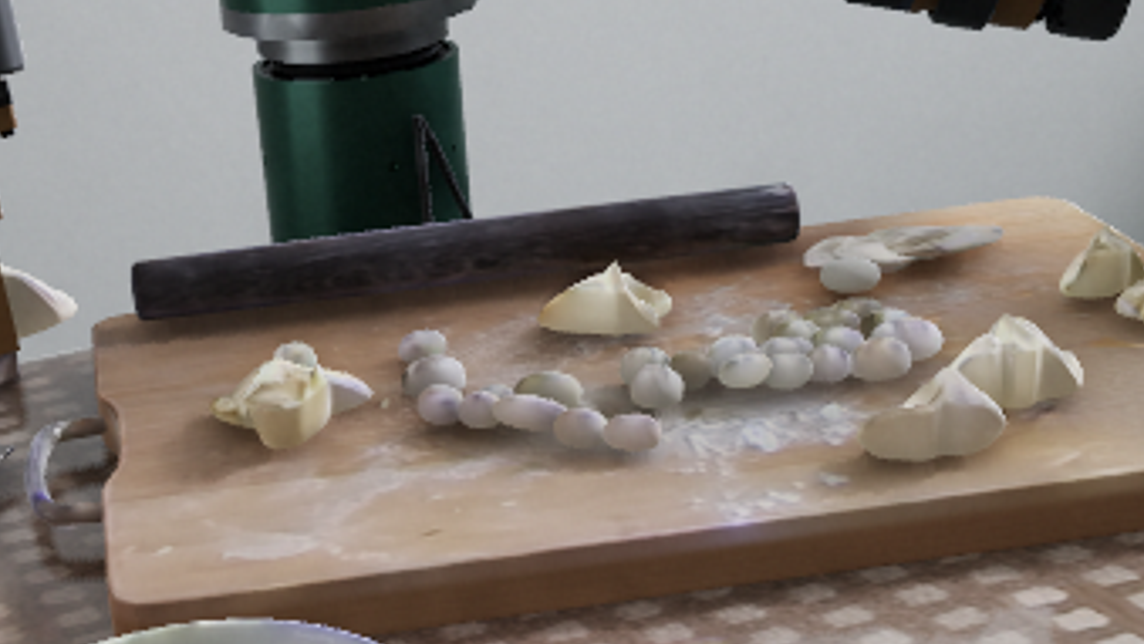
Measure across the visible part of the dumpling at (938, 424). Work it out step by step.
Physical span ≈ 3.5 cm
Edges: (885, 458), (985, 395)
Span in the image = √((985 - 885)² + (458 - 395)²) = 118 px
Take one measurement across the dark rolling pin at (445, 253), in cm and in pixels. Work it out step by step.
Physical span ≈ 26.3 cm
Edges: (131, 292), (799, 211)
Span in the image = √((799 - 131)² + (292 - 211)²) = 673 px
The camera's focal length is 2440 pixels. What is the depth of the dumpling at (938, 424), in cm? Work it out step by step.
Depth = focal length · physical span / span in the image = 2440 · 3.5 / 118 = 72.4 cm
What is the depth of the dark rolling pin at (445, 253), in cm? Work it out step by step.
Depth = focal length · physical span / span in the image = 2440 · 26.3 / 673 = 95.4 cm
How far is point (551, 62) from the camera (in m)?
2.45
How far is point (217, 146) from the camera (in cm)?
236.9
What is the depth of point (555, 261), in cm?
95.7
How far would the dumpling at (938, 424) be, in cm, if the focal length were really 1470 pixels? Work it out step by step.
Depth = focal length · physical span / span in the image = 1470 · 3.5 / 118 = 43.6 cm
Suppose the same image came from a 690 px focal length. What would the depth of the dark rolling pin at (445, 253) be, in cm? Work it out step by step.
Depth = focal length · physical span / span in the image = 690 · 26.3 / 673 = 27.0 cm
